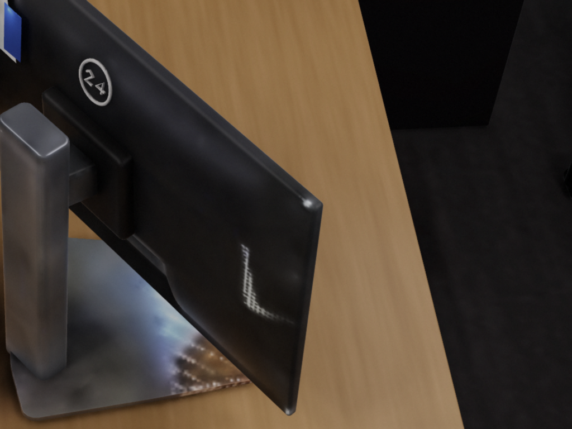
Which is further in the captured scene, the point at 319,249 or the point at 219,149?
the point at 319,249

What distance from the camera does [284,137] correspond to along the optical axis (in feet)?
6.505

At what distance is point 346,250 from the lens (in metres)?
1.879

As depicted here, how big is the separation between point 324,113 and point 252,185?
2.028 ft

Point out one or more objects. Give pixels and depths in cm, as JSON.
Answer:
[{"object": "monitor", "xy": [156, 185], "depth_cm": 151.3}]

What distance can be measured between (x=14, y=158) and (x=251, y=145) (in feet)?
0.765

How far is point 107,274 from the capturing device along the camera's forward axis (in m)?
1.811

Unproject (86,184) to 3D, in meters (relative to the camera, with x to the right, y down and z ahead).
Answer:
(-0.188, -0.029, 1.558)

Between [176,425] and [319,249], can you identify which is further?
[319,249]

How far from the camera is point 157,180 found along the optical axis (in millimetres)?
1507

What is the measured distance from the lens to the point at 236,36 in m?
2.087

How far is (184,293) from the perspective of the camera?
5.291 feet

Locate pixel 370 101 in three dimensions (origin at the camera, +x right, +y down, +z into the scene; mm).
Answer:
(104, -139, 2036)

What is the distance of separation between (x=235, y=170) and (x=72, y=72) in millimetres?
211

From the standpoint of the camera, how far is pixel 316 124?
2.002 m

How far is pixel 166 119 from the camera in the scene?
1455mm

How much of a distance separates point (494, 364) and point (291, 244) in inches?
54.14

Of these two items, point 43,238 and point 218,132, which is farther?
point 43,238
